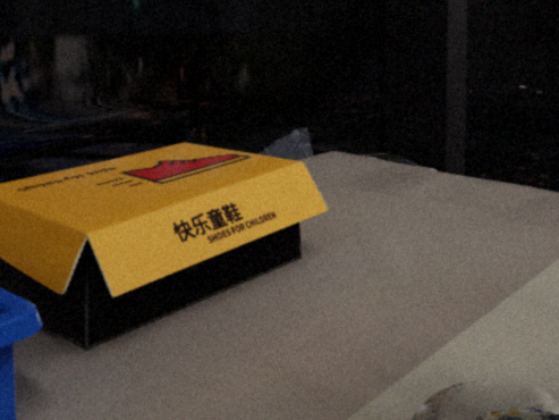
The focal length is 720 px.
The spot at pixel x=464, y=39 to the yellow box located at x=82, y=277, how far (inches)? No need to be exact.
around 50 in

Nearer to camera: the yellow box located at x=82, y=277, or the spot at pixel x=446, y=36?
the yellow box located at x=82, y=277

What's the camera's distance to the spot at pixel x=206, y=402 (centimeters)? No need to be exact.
around 39 cm

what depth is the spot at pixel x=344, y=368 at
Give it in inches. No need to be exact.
around 16 in

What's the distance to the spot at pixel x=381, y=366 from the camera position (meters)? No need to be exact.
around 0.41 m

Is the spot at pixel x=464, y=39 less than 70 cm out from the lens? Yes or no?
no

